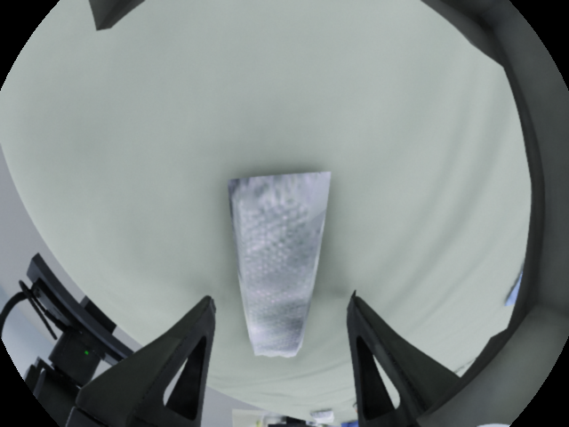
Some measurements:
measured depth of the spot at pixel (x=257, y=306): 89mm
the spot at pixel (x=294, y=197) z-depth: 65mm
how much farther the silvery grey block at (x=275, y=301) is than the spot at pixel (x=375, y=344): 24mm
